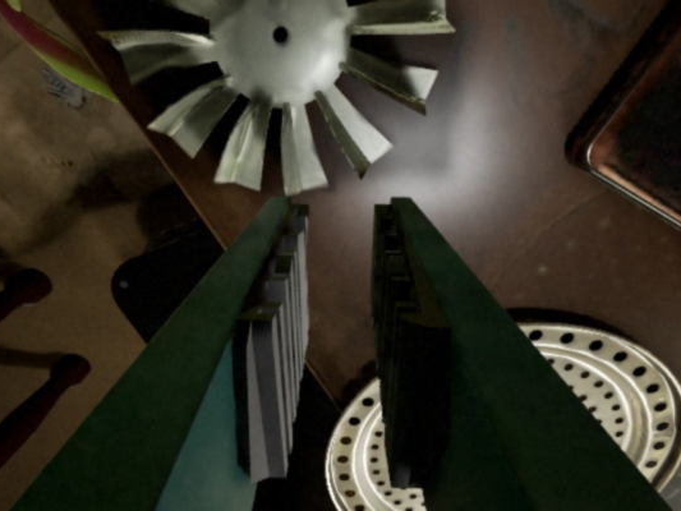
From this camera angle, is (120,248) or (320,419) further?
(120,248)

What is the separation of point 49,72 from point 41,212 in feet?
1.110

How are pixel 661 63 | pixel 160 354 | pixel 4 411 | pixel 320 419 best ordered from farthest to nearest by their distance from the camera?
pixel 4 411 > pixel 320 419 > pixel 661 63 > pixel 160 354

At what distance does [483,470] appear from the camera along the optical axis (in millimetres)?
26

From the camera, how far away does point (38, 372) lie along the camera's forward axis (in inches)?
44.43

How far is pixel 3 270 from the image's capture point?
3.219ft

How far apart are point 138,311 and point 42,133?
574 millimetres

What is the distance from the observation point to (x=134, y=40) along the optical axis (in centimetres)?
10.8

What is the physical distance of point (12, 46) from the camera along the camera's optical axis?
2.510 feet

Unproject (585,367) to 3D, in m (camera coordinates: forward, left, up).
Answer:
(0.168, -0.110, -0.050)

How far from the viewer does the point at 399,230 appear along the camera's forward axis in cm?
6.0

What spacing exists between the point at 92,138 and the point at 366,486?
956 mm

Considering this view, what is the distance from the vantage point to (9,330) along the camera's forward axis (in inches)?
41.81

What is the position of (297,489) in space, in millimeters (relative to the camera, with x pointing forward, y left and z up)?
(320, 37, -203)

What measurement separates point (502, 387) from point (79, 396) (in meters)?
1.490

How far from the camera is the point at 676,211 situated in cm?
13.0

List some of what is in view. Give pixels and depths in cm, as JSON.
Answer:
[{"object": "metal fan wheel", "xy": [288, 76], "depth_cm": 11.6}]

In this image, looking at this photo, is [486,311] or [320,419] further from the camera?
[320,419]
